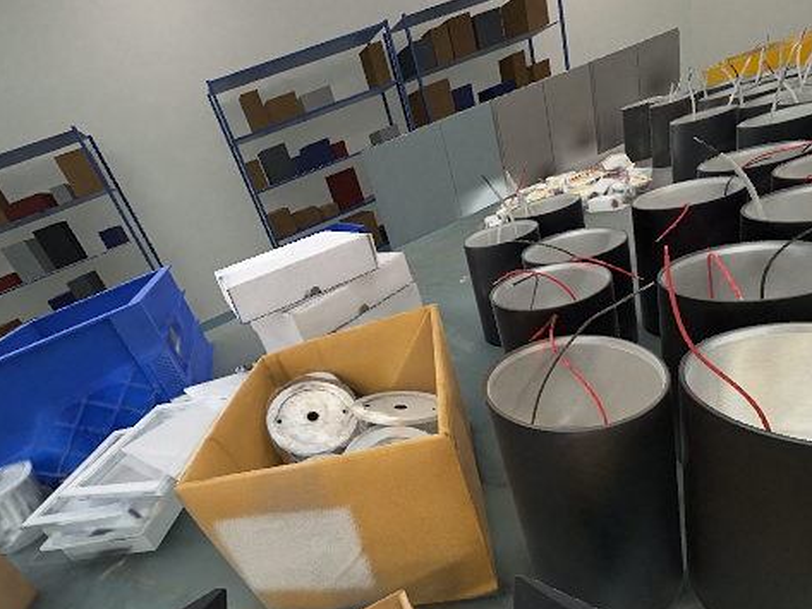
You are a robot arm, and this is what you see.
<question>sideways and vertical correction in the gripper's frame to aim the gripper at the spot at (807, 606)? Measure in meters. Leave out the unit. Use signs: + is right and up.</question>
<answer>(0.204, -0.064)</answer>
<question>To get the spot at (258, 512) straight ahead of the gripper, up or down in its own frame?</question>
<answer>down</answer>
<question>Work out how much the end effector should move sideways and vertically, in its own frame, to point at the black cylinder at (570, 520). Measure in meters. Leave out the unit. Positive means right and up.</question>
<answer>(0.118, -0.046)</answer>
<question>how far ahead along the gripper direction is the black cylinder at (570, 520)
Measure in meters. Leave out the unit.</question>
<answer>0.127</answer>
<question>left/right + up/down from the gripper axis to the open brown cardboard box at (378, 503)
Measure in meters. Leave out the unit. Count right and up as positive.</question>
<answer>(0.013, -0.053)</answer>
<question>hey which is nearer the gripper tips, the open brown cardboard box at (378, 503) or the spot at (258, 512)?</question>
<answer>open brown cardboard box at (378, 503)</answer>
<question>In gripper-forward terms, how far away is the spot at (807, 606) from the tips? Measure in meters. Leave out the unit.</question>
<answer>0.083</answer>
